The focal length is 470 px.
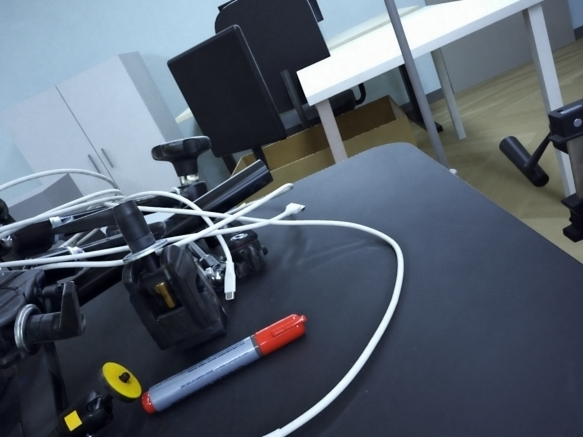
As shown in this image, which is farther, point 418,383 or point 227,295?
point 227,295

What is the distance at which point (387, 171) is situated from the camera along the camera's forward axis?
583mm

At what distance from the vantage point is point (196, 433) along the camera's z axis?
1.020 feet

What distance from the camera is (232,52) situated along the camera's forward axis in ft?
5.378

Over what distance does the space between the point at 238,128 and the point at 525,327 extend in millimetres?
1632

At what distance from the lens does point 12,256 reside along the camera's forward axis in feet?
1.417

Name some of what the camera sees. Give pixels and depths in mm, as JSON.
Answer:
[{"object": "white usb cables", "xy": [384, 324], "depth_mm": 317}, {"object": "white usb cable", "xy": [181, 243], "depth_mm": 389}, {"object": "black mounting equipment", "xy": [188, 277], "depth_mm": 358}, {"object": "black chair", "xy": [201, 78], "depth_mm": 1778}]

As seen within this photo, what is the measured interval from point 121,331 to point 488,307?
0.372 metres

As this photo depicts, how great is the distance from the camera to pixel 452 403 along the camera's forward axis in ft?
0.812

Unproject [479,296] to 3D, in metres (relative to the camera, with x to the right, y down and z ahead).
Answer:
(0.125, 0.052, 0.312)

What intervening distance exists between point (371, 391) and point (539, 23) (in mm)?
1448

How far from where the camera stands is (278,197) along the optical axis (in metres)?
0.678

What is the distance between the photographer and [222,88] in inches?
68.94

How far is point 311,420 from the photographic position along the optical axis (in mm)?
279

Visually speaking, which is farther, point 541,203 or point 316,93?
point 541,203

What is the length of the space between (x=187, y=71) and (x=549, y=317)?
5.677 ft

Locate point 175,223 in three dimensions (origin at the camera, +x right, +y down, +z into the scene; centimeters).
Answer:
(-11.6, 0.5, 47.1)
